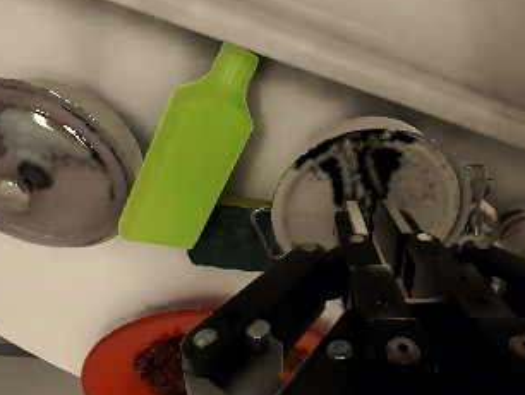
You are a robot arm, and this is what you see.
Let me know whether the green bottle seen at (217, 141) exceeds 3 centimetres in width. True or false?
True.
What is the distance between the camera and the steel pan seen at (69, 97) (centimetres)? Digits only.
16.2
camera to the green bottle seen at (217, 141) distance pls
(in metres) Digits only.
0.167
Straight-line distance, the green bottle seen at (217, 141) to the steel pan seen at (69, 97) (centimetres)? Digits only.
7.5
